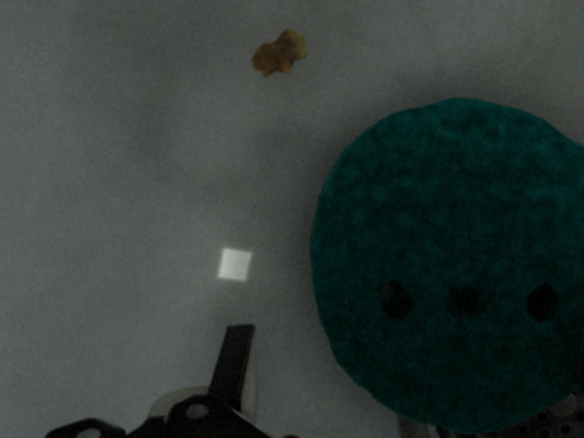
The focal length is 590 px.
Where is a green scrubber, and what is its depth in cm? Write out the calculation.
Pixel: (505, 340)
Edges: (378, 402), (549, 124)
Size in the image = √((549 − 378)² + (402 − 124)²) = 326 px
Physical size ≈ 9.2 cm
Depth = focal length × physical size / size in the image = 590 × 9.2 / 326 = 16.7 cm
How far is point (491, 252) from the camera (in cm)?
16.6
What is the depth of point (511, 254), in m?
0.17
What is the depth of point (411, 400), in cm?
17.1
